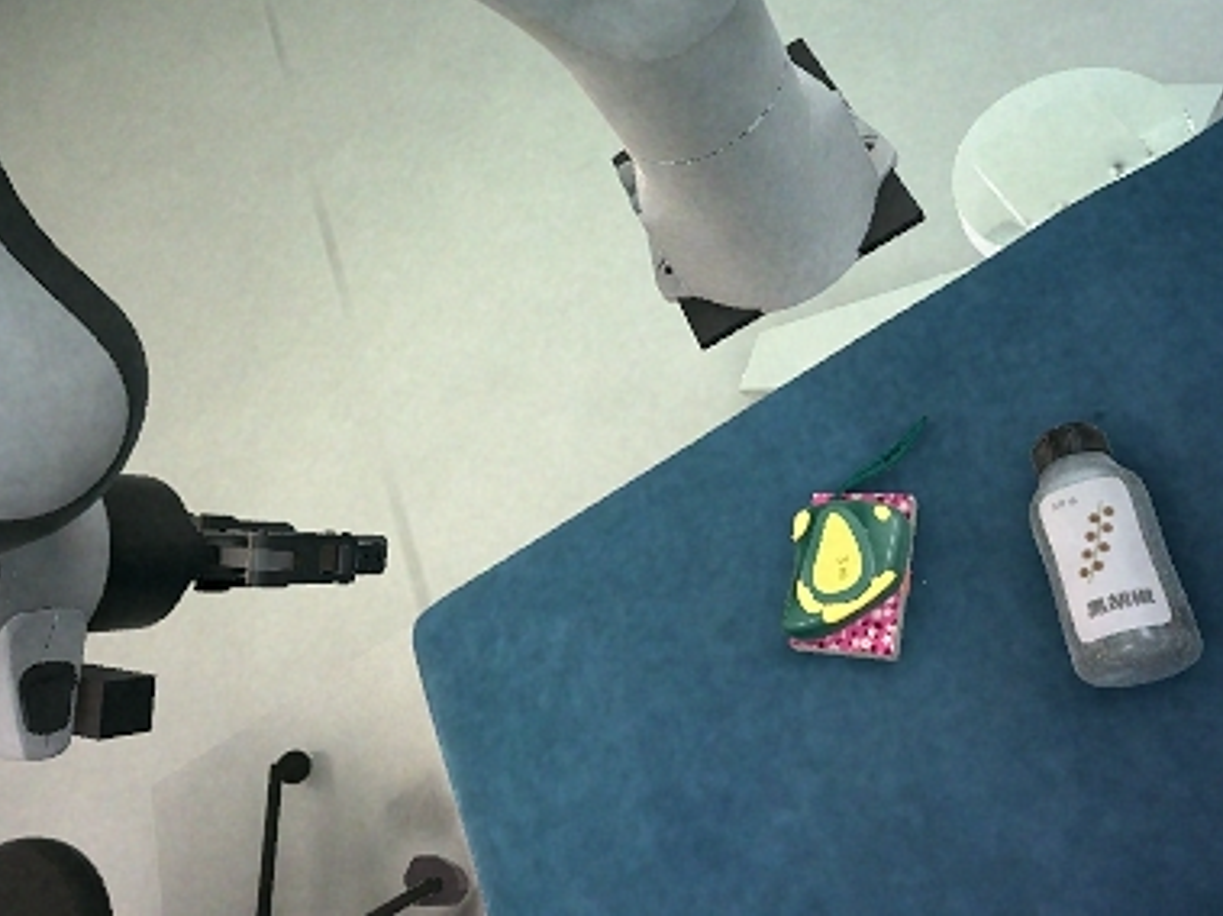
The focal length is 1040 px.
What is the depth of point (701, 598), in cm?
63.2
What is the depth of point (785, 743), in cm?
57.5
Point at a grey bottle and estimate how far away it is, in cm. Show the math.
Location: (1108, 575)
Endpoints: (1071, 454), (1147, 683)
Apparent size = √((1147 - 1071)² + (683 - 454)²) = 241 px
Physical size ≈ 11.6 cm
Depth = focal length × physical size / apparent size = 1040 × 11.6 / 241 = 50.1 cm
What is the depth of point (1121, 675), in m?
0.489
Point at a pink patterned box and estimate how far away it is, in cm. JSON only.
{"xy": [876, 627], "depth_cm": 56.6}
